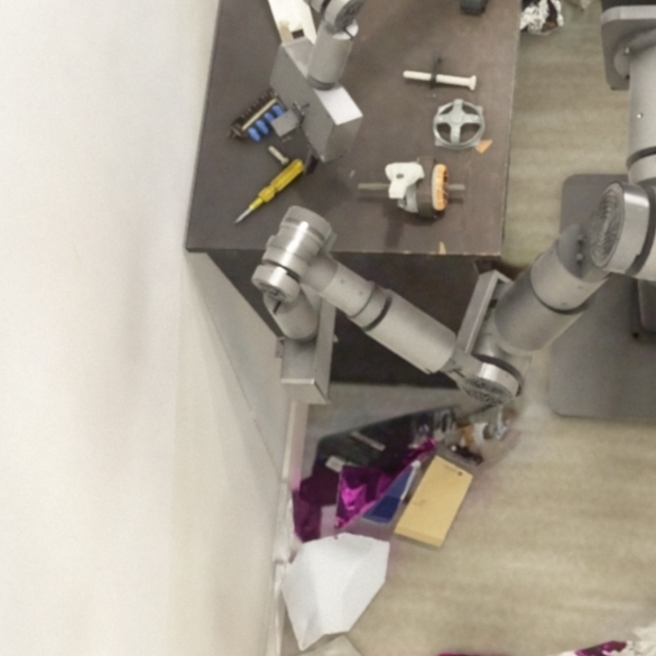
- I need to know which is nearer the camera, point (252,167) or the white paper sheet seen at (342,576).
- Point (252,167)
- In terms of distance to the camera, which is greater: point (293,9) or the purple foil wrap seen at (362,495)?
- The purple foil wrap seen at (362,495)
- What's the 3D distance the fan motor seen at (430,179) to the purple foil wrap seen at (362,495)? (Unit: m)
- Approx. 0.84 m
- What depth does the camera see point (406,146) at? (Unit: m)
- Approx. 2.26 m
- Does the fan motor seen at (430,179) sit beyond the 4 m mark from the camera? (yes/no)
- No
